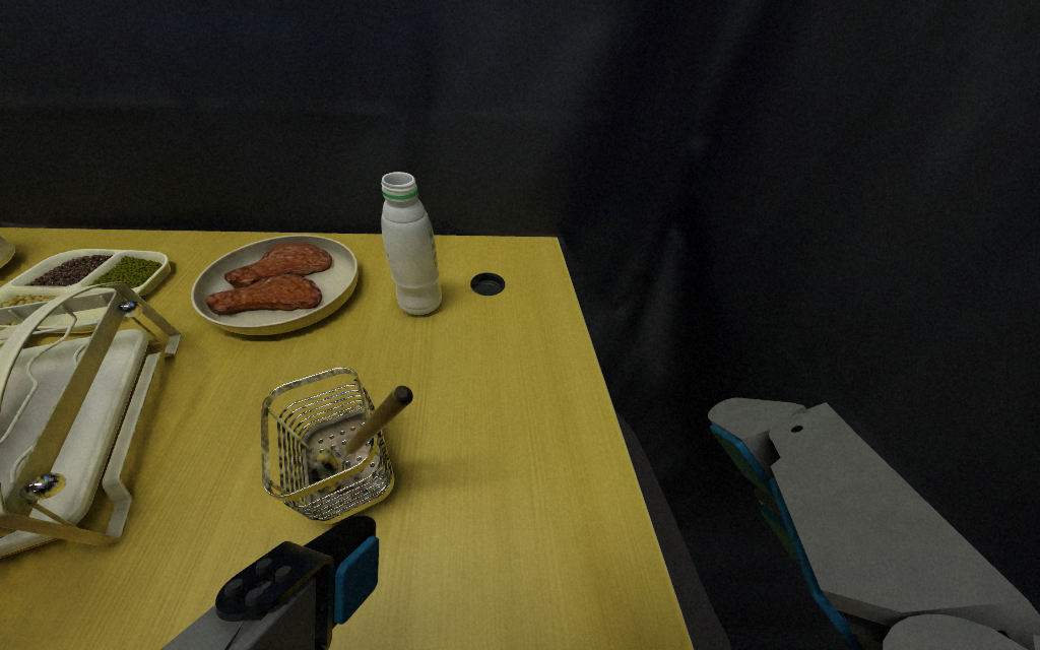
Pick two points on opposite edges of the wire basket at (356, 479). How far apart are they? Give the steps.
True size ≈ 13.4 cm
Edge pixels: (298, 379), (341, 519)
Size in pixels = √((341 − 298)² + (519 − 379)²) = 146 px
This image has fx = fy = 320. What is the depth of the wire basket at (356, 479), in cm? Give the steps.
Depth = focal length × true size ÷ size in pixels = 320 × 13.4 ÷ 146 = 29.4 cm
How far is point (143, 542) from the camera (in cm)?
28.6
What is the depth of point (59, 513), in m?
0.285
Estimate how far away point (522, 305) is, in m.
0.532
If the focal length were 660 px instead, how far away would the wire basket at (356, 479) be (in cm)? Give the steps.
Depth = focal length × true size ÷ size in pixels = 660 × 13.4 ÷ 146 = 60.6 cm
